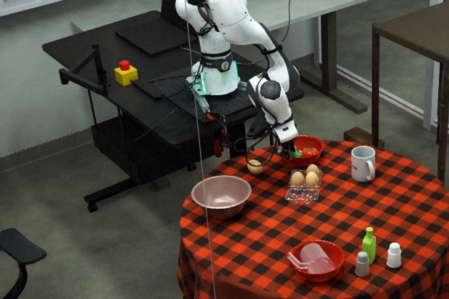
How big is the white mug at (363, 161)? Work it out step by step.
Actual span ≈ 12.6 cm
Endpoints: (363, 146), (363, 181)
Apparent span = 181 − 146 = 35 px
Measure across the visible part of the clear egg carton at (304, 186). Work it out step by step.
Actual span ≈ 10.2 cm
Endpoints: (289, 184), (318, 189)
Apparent span = √((318 − 289)² + (189 − 184)²) = 29 px
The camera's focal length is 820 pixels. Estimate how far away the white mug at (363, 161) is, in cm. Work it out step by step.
Distance = focal length × actual span / apparent span = 820 × 12.6 / 35 = 295.2 cm
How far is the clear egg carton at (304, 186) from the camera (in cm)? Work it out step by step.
Distance = focal length × actual span / apparent span = 820 × 10.2 / 29 = 288.4 cm
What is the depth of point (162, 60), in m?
3.524
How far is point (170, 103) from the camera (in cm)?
318.1
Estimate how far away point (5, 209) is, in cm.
419.5
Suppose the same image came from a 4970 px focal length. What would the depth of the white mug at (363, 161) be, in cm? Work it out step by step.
Distance = focal length × actual span / apparent span = 4970 × 12.6 / 35 = 1789.2 cm
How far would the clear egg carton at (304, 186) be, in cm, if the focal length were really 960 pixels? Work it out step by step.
Distance = focal length × actual span / apparent span = 960 × 10.2 / 29 = 337.7 cm
